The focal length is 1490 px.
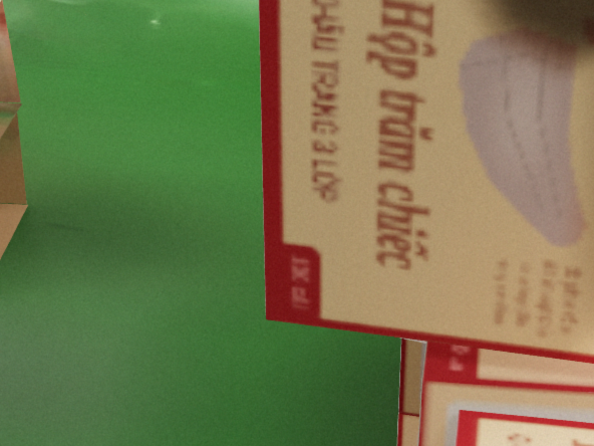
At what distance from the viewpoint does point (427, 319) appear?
77.1 centimetres

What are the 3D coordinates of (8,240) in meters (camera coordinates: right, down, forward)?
(-0.431, 0.026, 2.246)

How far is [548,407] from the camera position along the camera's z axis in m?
0.78

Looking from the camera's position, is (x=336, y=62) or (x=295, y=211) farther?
(x=295, y=211)

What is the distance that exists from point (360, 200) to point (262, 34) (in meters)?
0.10

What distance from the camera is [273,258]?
0.78 metres

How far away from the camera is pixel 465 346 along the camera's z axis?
0.78m

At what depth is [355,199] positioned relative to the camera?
74.5cm

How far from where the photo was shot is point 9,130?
2.27 m

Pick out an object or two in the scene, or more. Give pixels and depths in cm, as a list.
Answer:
- box [531,106]: 69.6 cm

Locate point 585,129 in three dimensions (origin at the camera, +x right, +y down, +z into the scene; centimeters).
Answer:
(13.5, -4.4, 69.5)

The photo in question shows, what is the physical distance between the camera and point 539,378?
2.573 feet

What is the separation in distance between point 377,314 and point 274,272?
0.191 feet

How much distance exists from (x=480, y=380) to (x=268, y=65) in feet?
0.67

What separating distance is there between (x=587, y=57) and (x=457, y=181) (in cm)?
9.1

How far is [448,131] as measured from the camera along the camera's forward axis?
71.3cm

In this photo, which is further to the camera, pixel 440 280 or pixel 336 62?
pixel 440 280
